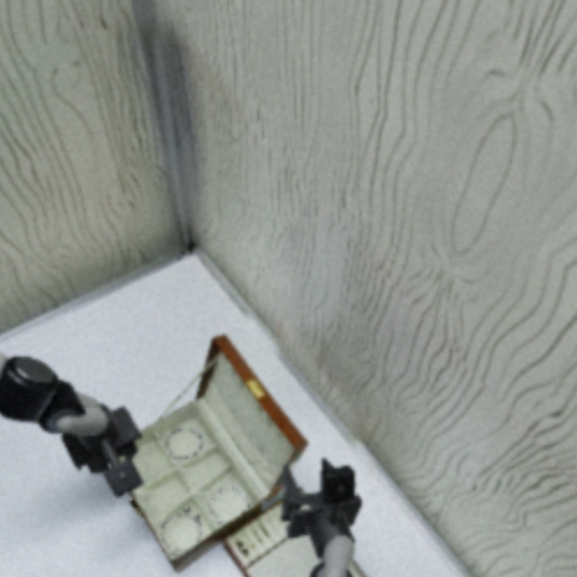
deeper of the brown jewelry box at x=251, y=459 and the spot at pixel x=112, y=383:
The spot at pixel x=112, y=383
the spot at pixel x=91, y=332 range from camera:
1128 millimeters
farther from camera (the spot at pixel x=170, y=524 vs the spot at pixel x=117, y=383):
The spot at pixel x=117, y=383
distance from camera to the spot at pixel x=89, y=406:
755 millimeters
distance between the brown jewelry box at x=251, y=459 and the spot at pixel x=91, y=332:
456 millimeters
